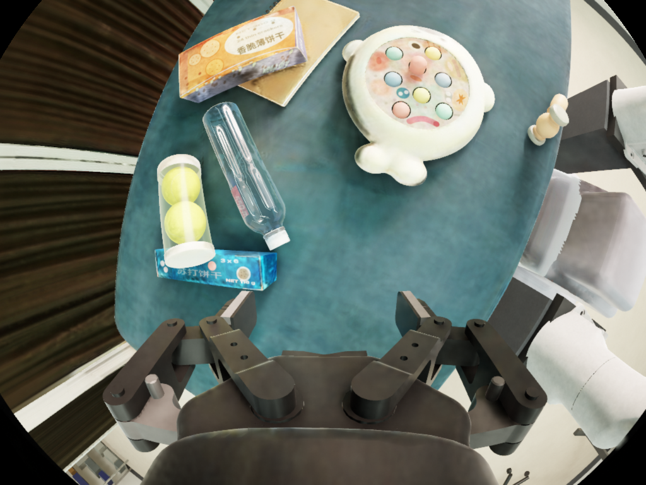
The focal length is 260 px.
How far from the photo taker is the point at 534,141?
27.2cm

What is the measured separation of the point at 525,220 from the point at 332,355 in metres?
0.383

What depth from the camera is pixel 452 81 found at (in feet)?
0.827

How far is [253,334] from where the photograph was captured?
40.9 centimetres

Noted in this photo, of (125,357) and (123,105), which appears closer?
(123,105)

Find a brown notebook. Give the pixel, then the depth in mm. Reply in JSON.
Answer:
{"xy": [321, 17], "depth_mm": 299}

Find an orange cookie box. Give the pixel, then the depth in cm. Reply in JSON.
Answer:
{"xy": [255, 52], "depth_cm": 28.0}

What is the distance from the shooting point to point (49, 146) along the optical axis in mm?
313

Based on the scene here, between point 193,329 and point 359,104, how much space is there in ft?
0.969

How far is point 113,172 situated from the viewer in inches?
21.21

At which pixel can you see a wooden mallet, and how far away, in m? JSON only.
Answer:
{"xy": [537, 131], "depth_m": 0.258}

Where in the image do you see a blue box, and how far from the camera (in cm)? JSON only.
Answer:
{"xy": [246, 271], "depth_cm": 34.2}

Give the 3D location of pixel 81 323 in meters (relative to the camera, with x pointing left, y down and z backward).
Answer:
(0.615, 0.204, -0.419)

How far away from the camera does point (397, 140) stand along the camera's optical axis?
283mm

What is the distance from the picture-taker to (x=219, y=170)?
1.230 feet

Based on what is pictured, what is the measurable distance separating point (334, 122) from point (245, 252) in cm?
23.1

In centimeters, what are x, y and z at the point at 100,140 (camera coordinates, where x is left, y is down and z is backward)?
(59.6, -27.3, -46.3)

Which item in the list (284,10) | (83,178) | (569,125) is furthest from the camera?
(83,178)

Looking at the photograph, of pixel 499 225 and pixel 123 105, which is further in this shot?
pixel 123 105

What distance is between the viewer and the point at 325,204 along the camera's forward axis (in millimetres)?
355

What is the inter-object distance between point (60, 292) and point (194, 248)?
1.600 feet

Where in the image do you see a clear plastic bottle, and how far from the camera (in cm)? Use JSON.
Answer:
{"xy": [226, 143], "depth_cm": 30.6}
